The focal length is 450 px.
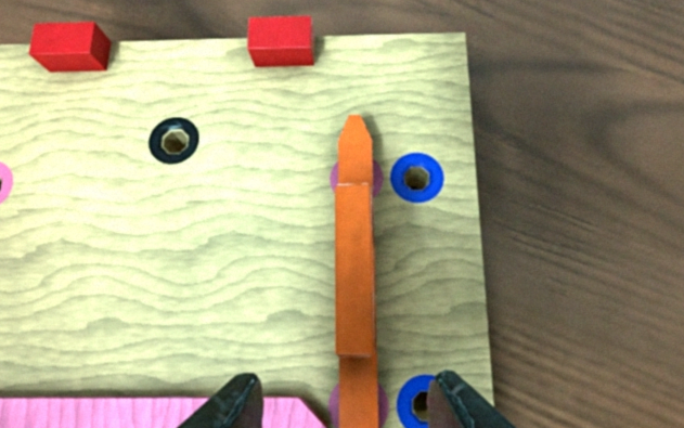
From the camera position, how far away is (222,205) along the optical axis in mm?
169

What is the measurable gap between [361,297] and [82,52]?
0.146 m

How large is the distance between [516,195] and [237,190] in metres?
0.155

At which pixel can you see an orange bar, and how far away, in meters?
(362,415), 0.135 meters

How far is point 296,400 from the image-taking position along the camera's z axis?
143 millimetres

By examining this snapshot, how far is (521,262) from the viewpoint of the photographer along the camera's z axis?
0.236 metres

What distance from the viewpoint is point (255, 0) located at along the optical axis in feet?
0.960

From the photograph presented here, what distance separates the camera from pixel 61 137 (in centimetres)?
18.1

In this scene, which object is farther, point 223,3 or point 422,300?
point 223,3

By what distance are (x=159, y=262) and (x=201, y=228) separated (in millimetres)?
19

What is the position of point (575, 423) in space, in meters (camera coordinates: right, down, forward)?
(0.114, 0.102, 0.213)

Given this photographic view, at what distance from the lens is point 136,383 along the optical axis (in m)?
0.153

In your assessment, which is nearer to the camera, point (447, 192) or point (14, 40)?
point (447, 192)

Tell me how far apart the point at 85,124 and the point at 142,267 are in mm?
64

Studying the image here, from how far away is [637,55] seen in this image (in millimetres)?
266

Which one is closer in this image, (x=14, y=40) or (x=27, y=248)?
(x=27, y=248)

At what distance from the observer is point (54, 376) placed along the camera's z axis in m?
0.155

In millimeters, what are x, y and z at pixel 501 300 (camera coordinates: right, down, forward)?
(83, 45, 231)
